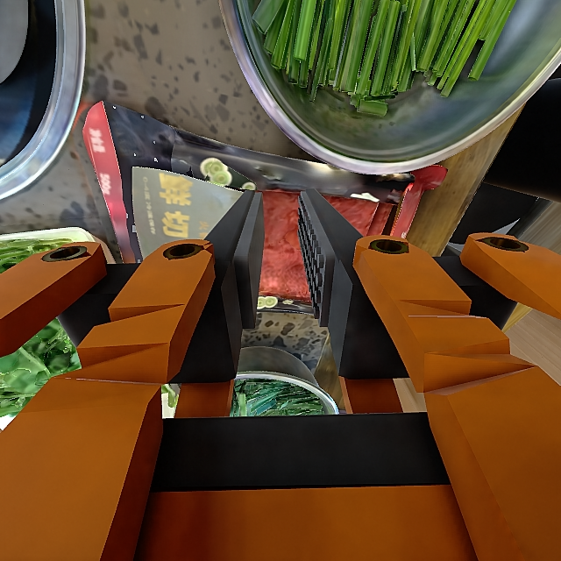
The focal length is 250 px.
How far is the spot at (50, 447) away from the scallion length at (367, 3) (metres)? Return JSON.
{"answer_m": 0.26}
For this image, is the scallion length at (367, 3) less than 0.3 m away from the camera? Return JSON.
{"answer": true}
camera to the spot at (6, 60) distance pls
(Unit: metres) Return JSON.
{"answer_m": 0.22}
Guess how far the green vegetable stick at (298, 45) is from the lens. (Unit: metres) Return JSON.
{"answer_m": 0.17}
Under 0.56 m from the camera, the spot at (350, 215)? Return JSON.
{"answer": true}
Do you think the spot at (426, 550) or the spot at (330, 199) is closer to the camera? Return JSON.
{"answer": "spot at (426, 550)"}
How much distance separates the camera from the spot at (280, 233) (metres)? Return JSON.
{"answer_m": 0.24}
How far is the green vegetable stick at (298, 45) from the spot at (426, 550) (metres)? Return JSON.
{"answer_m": 0.23}
